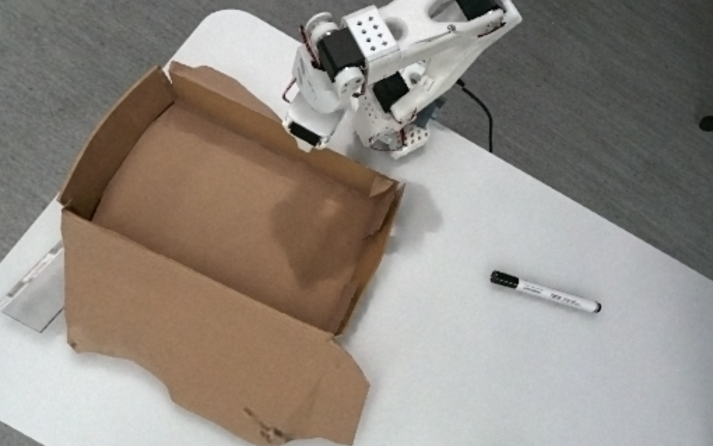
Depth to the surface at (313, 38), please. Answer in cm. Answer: 37.3 centimeters
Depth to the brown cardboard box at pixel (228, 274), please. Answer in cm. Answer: 51.1 centimeters
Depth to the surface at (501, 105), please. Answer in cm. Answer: 163.2 centimeters
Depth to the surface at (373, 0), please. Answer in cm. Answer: 162.1 centimeters
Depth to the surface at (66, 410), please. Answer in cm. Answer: 43.4 centimeters
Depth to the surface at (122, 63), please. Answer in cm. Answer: 131.8 centimeters
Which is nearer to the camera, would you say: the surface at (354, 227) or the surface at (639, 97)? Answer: the surface at (354, 227)
